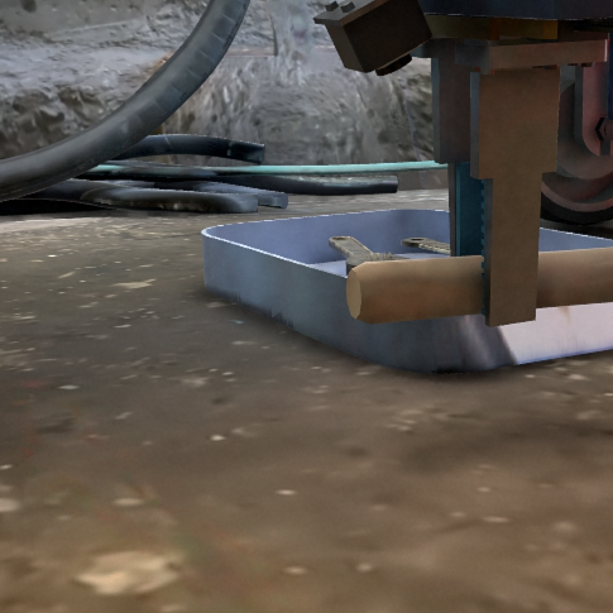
**Question:** Depth estimate for point (400, 290), please. [inches]
**Answer:** 12.4

**Question:** I'm checking: point (120, 309) further than 50 inches from the camera?
**Answer:** no

**Question:** distance from camera to point (218, 336)? [inches]
**Answer:** 19.6

**Question:** Straight-line distance, point (218, 336) to point (120, 309)? [inches]
**Answer:** 4.1

